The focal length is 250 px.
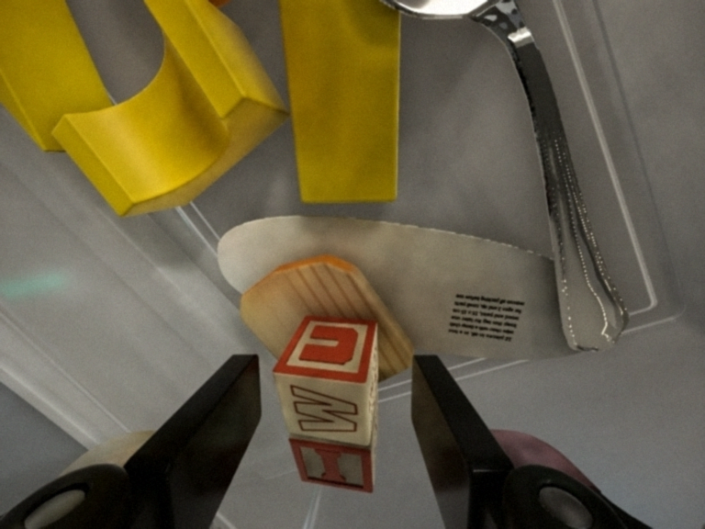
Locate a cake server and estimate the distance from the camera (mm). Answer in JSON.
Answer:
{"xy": [582, 262], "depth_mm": 75}

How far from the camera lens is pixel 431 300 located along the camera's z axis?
9.9 cm

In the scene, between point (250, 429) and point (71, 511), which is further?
point (250, 429)

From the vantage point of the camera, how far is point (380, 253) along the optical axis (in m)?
0.095

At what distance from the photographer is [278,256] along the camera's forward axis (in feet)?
0.343

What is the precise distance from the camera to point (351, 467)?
92mm

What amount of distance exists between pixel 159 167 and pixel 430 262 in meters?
0.099

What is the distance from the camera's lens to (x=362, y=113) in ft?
0.231

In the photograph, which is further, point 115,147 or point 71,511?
point 115,147

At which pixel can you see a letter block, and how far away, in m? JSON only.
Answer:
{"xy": [320, 465], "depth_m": 0.095}

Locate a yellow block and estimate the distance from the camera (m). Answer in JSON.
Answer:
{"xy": [157, 140], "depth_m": 0.082}

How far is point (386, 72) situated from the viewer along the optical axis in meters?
0.066

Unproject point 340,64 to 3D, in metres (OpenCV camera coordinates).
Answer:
(-0.003, -0.054, 0.067)

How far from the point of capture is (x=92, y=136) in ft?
0.245

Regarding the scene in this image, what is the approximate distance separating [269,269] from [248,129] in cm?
5.4

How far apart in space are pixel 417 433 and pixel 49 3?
17.7cm

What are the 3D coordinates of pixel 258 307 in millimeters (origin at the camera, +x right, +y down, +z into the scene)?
(-40, 18, 107)

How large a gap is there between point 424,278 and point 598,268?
0.053 meters

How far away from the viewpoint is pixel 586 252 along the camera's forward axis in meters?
0.075
